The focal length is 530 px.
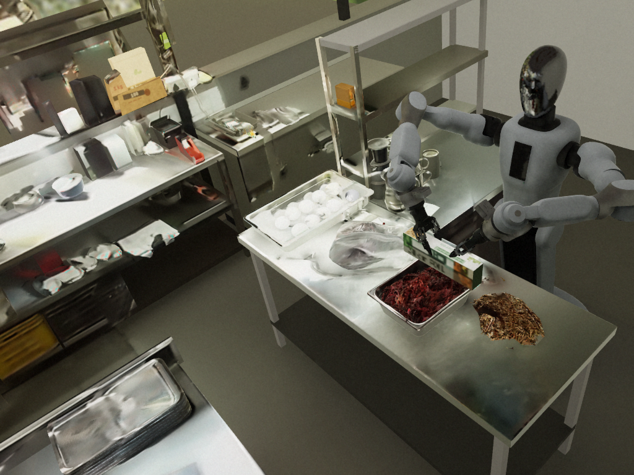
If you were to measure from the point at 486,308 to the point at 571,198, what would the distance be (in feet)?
1.981

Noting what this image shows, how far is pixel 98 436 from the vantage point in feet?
5.602

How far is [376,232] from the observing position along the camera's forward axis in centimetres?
220.6

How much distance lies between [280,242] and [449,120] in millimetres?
896

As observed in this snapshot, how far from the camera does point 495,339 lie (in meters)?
1.859

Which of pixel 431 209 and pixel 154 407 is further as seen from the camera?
pixel 431 209

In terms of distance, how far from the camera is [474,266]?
1.777m

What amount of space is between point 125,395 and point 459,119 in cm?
160.7

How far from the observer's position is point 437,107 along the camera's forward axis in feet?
6.808

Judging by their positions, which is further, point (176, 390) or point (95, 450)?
point (176, 390)

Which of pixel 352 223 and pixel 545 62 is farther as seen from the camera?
pixel 352 223

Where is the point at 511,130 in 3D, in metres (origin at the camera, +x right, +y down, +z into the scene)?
(0.732, -0.404, 1.978)

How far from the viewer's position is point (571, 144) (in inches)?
73.77

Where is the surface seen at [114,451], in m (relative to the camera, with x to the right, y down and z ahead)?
(-0.644, 0.684, 1.677)

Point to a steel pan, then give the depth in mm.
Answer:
(417,263), 2099 mm

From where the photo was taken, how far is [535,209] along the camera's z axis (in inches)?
58.76

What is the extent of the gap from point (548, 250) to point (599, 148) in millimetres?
583

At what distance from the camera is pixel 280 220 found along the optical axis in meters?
2.545
